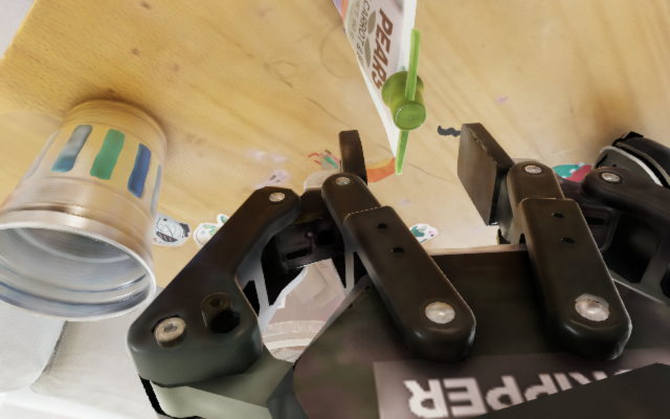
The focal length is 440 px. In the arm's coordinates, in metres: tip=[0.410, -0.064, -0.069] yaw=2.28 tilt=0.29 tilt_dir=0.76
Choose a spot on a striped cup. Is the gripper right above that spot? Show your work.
Striped cup: pixel (97, 227)
Where the gripper would land: (400, 126)
Gap right in the image ≈ -0.149 m
Gap up in the image ≈ -0.059 m
Image right, in the arm's axes = (cos(yaw), sin(yaw)) = (cos(2.28), sin(2.28)) = (-0.651, 0.759)
Image up, in the arm's axes = (-sin(yaw), cos(yaw)) = (-0.759, -0.651)
Move = gap right × image right + gap up × image up = -0.149 × (-0.651, 0.759) + (-0.059) × (-0.759, -0.651) = (0.142, -0.075) m
New position = tip + move = (0.410, -0.064) + (0.142, -0.075) = (0.552, -0.139) m
Length of the move = √(0.142² + (-0.075)²) = 0.161 m
Lined up (within 0.02 m)? 0.161 ≥ 0.02, so no
